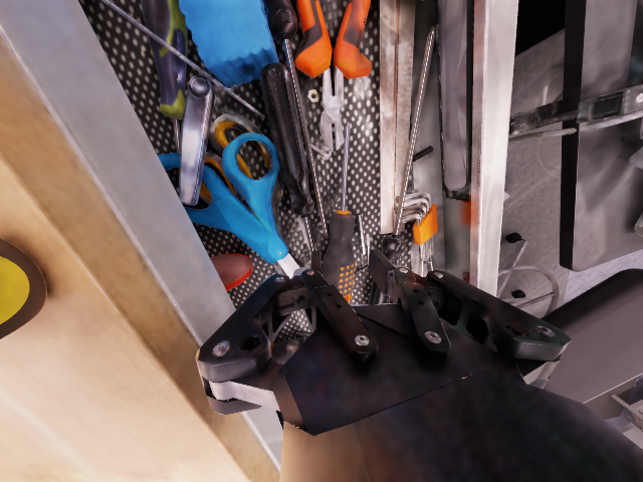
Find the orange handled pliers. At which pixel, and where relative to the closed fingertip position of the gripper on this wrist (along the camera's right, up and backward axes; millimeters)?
(316, 62), offset (-23, 141, 35)

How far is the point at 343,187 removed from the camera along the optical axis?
0.162 meters

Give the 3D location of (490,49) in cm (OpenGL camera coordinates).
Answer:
(9.1, 10.3, -10.2)

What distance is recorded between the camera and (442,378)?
0.058 meters

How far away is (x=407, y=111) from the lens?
15.2 centimetres

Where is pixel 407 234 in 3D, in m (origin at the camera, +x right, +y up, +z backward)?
(0.088, 0.007, -0.195)

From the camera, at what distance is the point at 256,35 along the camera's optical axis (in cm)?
11.4

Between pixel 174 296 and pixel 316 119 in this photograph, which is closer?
pixel 174 296

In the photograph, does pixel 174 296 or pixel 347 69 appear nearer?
pixel 174 296

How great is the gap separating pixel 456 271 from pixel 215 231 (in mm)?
245

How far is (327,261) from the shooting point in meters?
0.176

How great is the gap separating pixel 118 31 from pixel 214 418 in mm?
253

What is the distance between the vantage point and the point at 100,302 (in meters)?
0.066

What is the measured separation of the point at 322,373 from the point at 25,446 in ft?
0.487

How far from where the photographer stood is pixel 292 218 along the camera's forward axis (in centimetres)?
18.2

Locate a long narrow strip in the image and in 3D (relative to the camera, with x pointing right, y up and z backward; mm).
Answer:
(395,76), at (56, 124, -143)

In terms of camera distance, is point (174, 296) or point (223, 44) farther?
point (223, 44)

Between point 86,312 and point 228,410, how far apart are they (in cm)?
6.1

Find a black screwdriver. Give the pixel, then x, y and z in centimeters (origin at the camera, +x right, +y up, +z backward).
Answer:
(270, 73), at (-3.4, 11.2, -12.7)

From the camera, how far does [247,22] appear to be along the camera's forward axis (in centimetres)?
11.2
